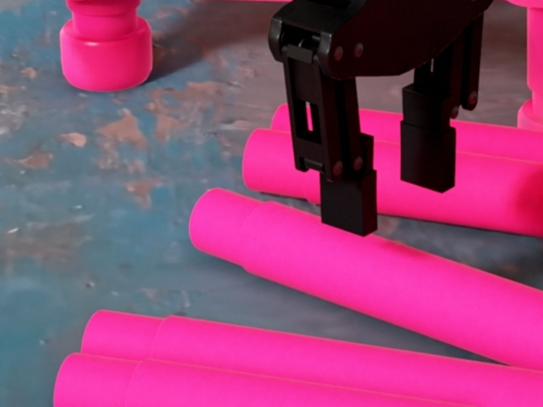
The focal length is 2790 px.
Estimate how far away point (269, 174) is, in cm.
100.1
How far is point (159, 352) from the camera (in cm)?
86.1
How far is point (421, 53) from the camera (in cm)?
88.3
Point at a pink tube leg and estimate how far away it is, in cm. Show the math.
Position in the image: (496, 302)
Edges: (398, 325), (423, 251)
Size in pixels = √((423 − 398)² + (325 − 251)²) = 78 px
Physical size ≈ 2.5 cm
Depth = focal length × physical size / size in pixels = 2790 × 2.5 / 78 = 89.4 cm
